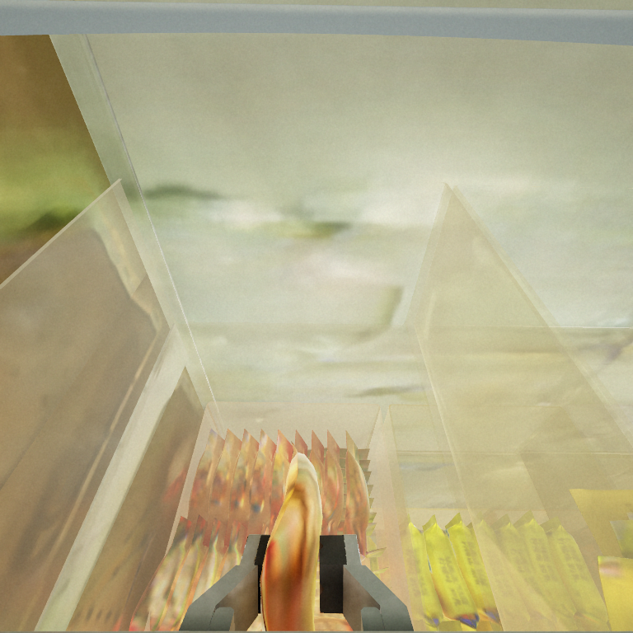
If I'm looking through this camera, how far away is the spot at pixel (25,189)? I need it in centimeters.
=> Around 21.7 centimeters.
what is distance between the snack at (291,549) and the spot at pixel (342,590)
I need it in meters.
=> Estimated: 0.022 meters.
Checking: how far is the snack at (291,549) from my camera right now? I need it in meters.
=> It's about 0.117 meters away.
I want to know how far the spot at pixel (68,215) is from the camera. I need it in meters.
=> I'd say 0.256 meters.
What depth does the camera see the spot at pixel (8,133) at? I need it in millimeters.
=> Close to 202 millimeters.
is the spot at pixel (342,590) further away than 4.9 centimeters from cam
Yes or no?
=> yes
